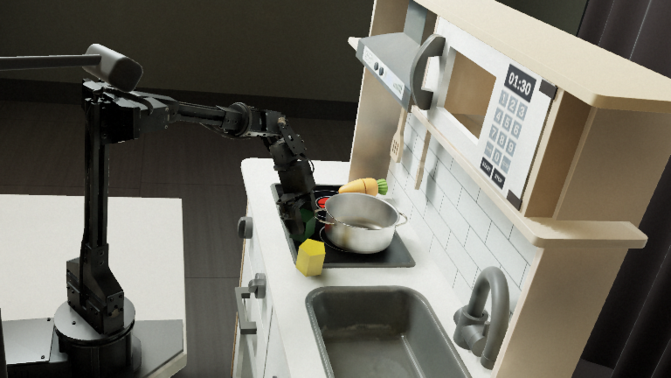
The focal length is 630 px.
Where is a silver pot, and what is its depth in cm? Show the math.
Location: (348, 228)
Edges: (329, 197), (388, 245)
Span in pixels = sqrt((388 - 329)^2 + (245 - 197)^2) = 76 px
Actual span ≈ 12.4 cm
Distance from the camera = focal length * actual span / span in pixels = 630 * 12.4 / 76 = 102.8 cm
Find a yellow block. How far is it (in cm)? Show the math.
Location: (313, 248)
Edges: (307, 276), (314, 240)
Span in pixels = sqrt((314 - 307)^2 + (276 - 240)^2) = 37 px
Actual span ≈ 5.2 cm
Distance from the camera = focal length * actual span / span in pixels = 630 * 5.2 / 37 = 88.5 cm
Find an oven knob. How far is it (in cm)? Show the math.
Location: (258, 284)
Edges: (257, 273), (257, 299)
Span in pixels = 299 - 273 = 26 px
Actual span ≈ 4.0 cm
Distance from the camera = focal length * actual span / span in pixels = 630 * 4.0 / 26 = 96.9 cm
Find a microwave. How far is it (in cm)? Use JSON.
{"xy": [505, 122], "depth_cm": 61.1}
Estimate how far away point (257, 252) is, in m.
1.07
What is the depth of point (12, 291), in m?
0.98
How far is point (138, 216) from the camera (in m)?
1.23
